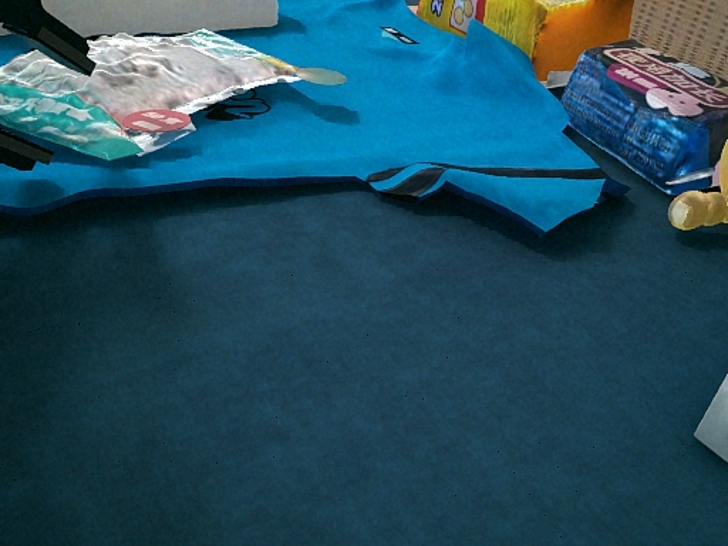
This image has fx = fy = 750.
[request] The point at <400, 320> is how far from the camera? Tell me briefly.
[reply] The point at <400, 320> has a depth from the camera of 0.333 m.
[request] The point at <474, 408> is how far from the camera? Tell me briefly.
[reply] The point at <474, 408> has a depth from the camera of 0.292 m.
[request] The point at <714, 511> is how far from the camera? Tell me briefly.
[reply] The point at <714, 511> has a depth from the camera of 0.263 m.
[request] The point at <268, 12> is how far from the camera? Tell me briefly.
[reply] The point at <268, 12> has a depth from the camera of 0.644 m.
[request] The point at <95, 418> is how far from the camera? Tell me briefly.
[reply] The point at <95, 418> has a depth from the camera of 0.264 m.
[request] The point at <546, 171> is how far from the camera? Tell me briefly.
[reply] The point at <546, 171> has a depth from the camera of 0.481 m.
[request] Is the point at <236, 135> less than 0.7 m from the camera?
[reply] Yes.
